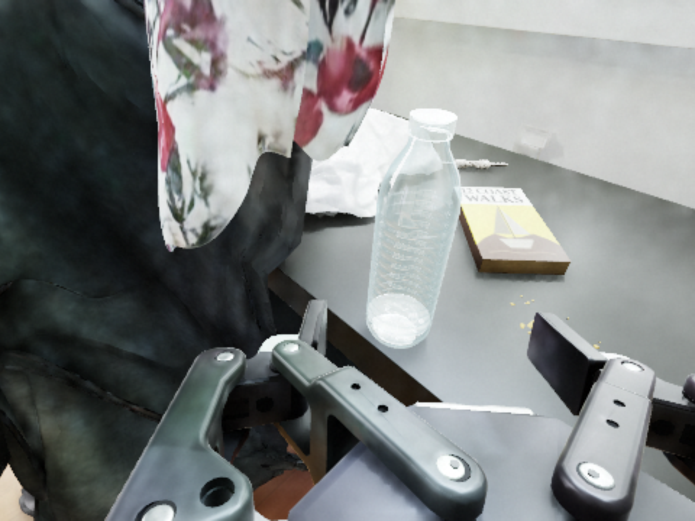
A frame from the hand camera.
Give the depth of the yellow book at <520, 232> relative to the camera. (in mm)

The depth is 467 mm.

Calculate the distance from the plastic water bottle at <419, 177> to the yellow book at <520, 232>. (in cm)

Around 28.5 cm, point to point.

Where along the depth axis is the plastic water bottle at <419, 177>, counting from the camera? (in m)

It's 0.239 m away.

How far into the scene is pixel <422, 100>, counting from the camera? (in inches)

49.4 in or so.

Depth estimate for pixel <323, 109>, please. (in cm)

I'd say 25.5 cm.

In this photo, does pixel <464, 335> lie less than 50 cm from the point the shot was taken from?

Yes.

